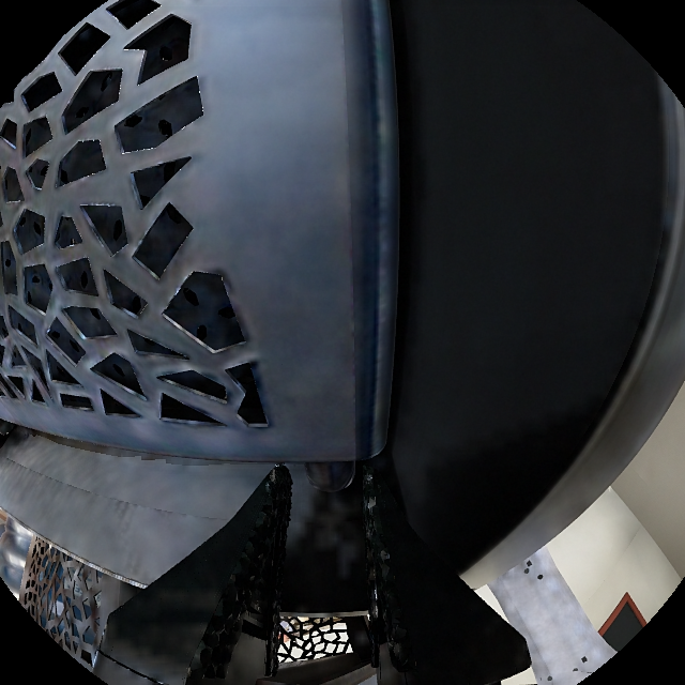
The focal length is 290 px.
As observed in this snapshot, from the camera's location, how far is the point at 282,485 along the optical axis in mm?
84

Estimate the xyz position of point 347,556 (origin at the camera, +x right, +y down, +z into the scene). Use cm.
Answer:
(0.2, 8.2, 8.8)

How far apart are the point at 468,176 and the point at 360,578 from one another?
0.401 ft

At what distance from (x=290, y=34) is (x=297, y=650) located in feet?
4.844

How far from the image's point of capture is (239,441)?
0.259 feet

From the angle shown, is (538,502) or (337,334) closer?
(538,502)

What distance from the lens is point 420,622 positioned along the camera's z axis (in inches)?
1.21

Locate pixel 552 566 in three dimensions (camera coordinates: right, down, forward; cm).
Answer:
(16.7, 17.8, 13.2)

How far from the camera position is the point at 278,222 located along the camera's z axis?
50 millimetres

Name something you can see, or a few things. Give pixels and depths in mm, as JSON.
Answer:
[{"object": "black patterned plastic panel", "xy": [248, 186], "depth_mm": 46}]

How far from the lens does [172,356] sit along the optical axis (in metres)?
0.064

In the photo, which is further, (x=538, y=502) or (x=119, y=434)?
(x=119, y=434)

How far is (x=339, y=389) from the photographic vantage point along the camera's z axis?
0.070 metres

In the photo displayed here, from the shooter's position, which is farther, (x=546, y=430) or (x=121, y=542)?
(x=121, y=542)

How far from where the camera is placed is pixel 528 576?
5.03 inches

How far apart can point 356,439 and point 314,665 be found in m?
0.298

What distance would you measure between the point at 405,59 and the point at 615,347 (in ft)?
0.266

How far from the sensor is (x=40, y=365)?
0.091 m
